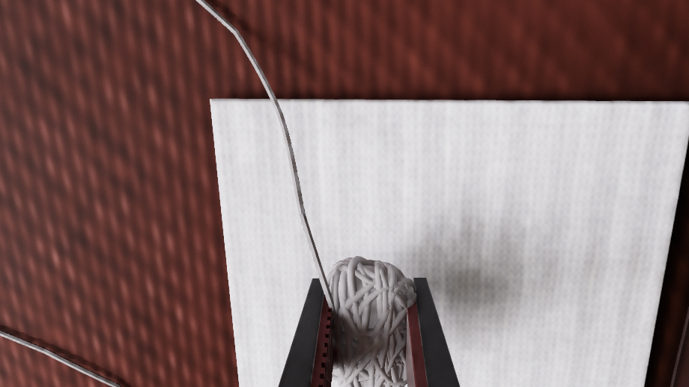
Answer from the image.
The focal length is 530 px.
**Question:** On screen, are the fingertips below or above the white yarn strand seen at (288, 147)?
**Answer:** below

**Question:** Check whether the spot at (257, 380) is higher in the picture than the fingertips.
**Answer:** no

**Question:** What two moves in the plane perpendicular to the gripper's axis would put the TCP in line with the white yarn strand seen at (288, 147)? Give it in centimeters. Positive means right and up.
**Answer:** -2.6, 5.5

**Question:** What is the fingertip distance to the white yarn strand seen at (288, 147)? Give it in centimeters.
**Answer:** 6.2

